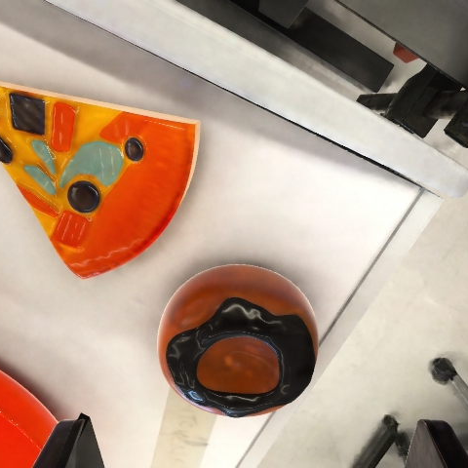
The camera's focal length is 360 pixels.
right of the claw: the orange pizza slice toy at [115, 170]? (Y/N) N
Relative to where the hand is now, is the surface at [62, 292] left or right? Left
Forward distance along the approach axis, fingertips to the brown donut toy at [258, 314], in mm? Around 27mm
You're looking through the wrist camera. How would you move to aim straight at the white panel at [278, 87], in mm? Right: 5mm, up: 81mm
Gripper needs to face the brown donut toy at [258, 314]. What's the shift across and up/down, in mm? Right: 2mm, up: 13mm
